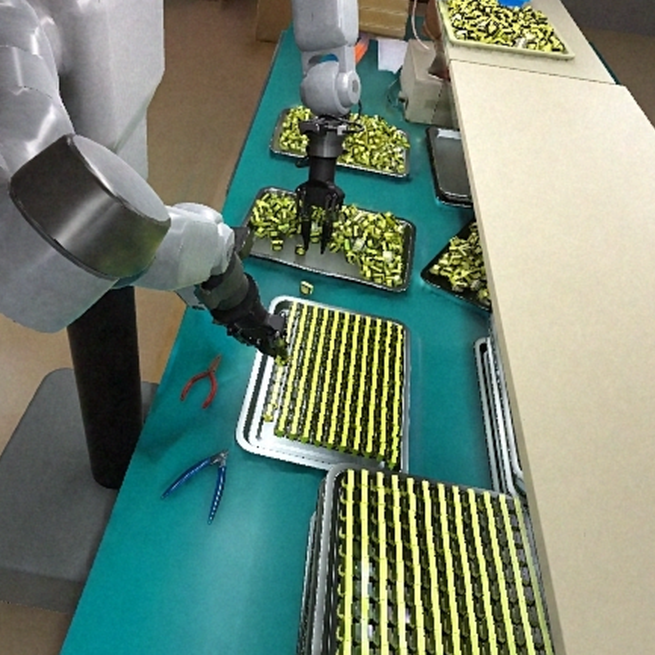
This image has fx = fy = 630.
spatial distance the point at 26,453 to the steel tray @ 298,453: 82.3 centimetres
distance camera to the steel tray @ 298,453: 100.5 centimetres
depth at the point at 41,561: 128.2 centimetres
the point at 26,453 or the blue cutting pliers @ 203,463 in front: The blue cutting pliers @ 203,463
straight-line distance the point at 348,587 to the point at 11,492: 99.2 centimetres
